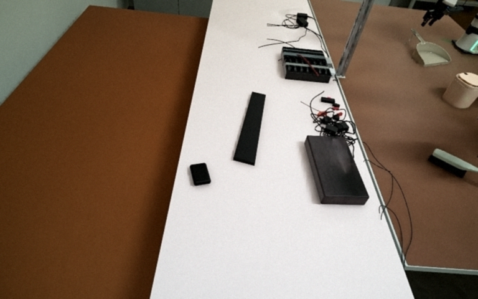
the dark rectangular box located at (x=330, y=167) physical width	0.17 metres
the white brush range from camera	1.24 metres
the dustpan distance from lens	1.99 metres
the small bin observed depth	1.53 metres
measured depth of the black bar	1.31 metres
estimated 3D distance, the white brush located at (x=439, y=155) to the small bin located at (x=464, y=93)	0.51 metres
